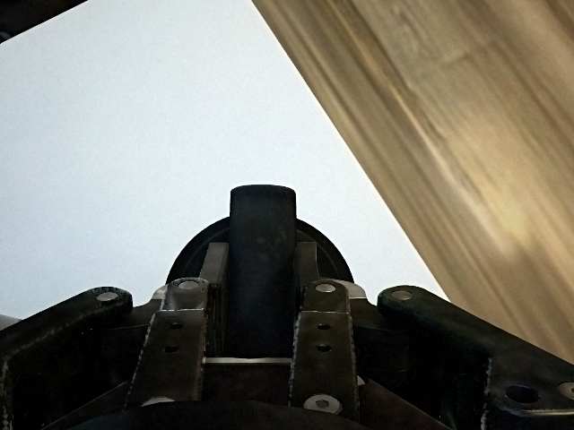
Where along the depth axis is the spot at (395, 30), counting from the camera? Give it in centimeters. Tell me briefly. 128.3 cm.
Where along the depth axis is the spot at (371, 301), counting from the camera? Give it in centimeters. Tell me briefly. 40.1 cm.
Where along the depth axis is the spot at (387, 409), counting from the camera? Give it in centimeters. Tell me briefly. 10.2 cm.
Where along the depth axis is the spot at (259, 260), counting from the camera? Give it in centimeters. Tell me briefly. 18.3 cm.
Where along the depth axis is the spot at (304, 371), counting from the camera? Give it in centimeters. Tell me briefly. 10.2 cm.
